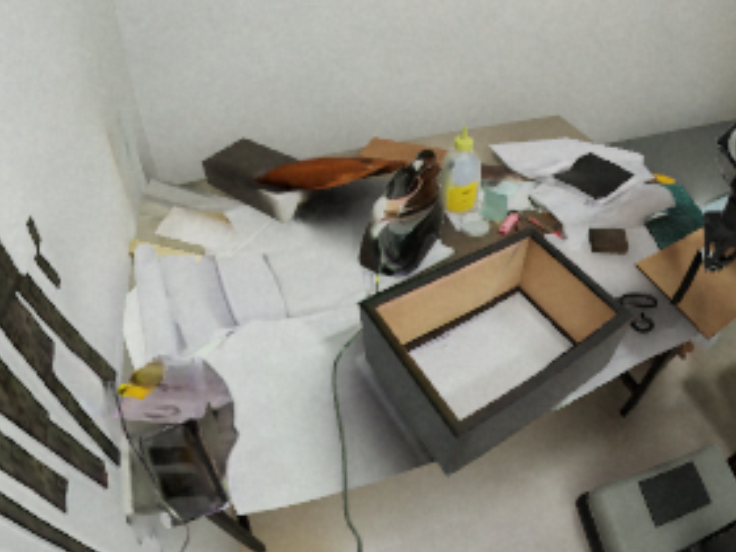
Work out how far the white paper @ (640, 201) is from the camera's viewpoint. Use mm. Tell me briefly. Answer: It's 1048 mm away.
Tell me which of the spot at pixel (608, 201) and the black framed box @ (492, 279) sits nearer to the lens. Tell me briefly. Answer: That would be the black framed box @ (492, 279).
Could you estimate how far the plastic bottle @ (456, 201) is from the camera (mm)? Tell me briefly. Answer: That's 1084 mm.
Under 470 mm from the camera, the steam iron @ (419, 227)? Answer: No
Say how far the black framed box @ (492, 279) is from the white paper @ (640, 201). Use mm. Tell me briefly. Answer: The distance is about 527 mm.
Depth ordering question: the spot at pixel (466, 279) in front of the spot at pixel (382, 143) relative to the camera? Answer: Yes
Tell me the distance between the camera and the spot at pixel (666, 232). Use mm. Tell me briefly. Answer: Around 1008 mm.
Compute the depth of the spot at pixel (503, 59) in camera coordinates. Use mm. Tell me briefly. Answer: Around 1535 mm.
